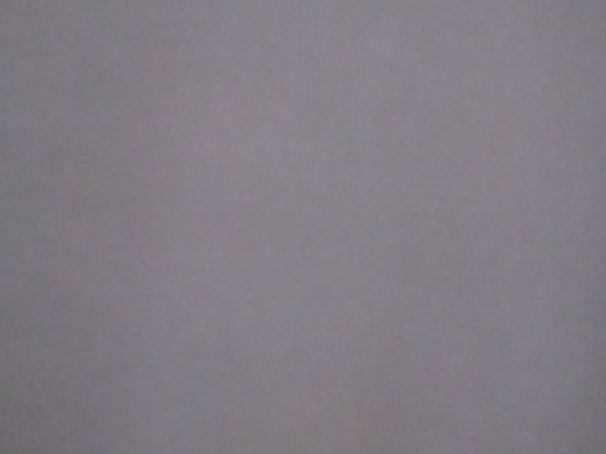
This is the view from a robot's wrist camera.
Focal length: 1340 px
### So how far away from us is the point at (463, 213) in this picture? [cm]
32.1cm

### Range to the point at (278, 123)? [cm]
33.3cm

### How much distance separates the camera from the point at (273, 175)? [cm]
32.8cm

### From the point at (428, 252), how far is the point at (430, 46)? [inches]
2.2in

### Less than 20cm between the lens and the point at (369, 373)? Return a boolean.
false

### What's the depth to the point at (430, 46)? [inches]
13.3in

